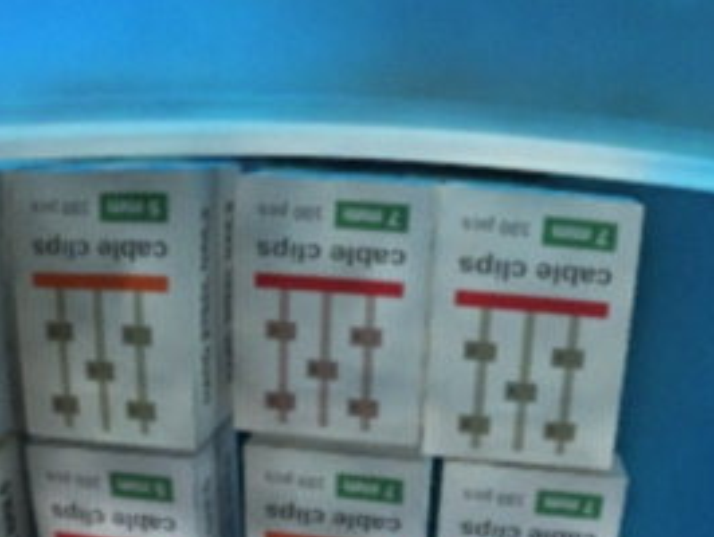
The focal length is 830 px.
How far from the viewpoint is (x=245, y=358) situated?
0.955 feet

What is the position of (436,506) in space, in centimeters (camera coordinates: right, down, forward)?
(3.0, 9.3, 31.5)

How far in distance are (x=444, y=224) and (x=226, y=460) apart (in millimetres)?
125

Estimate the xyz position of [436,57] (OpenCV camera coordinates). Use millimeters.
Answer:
(7, -19, 73)

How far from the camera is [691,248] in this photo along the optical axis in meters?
0.282

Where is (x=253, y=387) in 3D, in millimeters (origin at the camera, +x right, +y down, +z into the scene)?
(-37, 42, 292)

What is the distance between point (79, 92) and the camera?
0.079 meters

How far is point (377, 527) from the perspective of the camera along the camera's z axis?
29.3cm

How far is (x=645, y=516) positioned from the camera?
0.300 metres

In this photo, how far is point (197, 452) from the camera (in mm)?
281

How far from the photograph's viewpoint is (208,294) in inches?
11.02

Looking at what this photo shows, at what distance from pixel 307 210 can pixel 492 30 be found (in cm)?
21.0

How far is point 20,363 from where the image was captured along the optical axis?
0.947ft

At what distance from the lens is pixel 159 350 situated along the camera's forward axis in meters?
0.269
